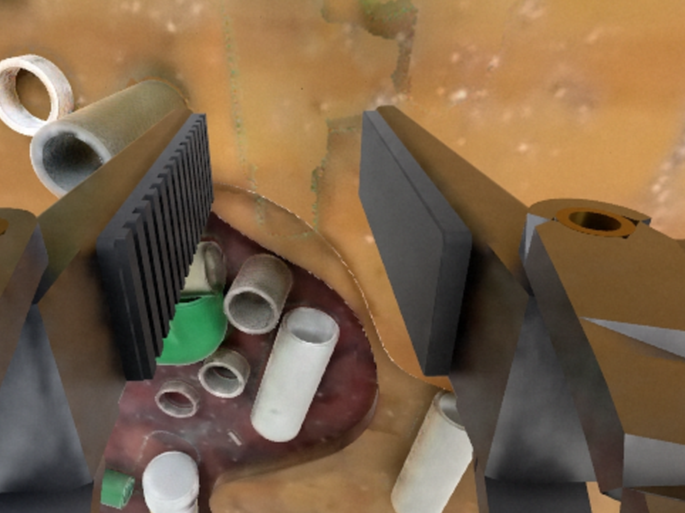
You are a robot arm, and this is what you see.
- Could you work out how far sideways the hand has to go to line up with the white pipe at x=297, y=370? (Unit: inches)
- right 0.2 in
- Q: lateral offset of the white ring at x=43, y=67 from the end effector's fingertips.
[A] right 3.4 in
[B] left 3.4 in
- [B] left 3.4 in
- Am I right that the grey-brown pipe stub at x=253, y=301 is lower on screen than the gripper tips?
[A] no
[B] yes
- [B] yes
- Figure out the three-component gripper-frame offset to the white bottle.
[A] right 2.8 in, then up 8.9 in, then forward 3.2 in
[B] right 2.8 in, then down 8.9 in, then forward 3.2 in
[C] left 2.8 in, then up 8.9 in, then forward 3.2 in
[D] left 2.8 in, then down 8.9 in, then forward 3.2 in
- [D] left 2.8 in, then down 8.9 in, then forward 3.2 in
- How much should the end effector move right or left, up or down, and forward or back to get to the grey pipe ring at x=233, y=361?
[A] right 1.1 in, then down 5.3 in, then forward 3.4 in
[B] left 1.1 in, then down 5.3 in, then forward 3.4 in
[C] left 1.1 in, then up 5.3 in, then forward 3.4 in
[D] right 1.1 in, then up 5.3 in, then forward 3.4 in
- [B] left 1.1 in, then down 5.3 in, then forward 3.4 in
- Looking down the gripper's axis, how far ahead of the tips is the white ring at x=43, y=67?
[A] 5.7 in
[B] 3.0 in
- [B] 3.0 in
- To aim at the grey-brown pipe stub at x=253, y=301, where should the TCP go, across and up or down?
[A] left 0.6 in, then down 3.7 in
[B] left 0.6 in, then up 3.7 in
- [A] left 0.6 in, then down 3.7 in
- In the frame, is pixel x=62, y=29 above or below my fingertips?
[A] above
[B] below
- [A] above
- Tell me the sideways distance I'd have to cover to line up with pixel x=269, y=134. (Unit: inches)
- left 0.2 in
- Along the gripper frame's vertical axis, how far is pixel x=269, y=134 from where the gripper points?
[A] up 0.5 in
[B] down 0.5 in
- [B] down 0.5 in
